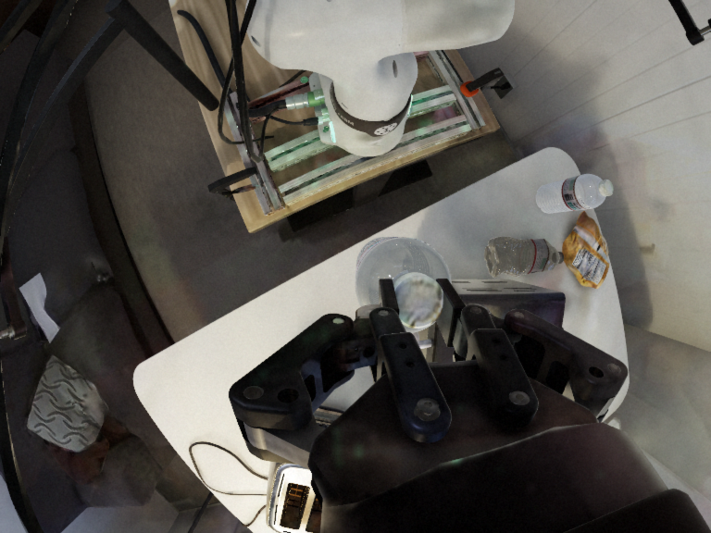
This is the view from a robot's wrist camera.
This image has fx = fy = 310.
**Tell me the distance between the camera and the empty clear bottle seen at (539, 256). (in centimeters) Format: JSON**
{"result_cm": 52.2}

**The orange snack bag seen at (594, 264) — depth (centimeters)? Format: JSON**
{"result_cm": 55.3}

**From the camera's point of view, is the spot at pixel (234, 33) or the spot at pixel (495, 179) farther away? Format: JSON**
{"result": "spot at pixel (495, 179)"}

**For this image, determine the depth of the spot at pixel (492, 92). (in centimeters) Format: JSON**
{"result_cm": 116.3}

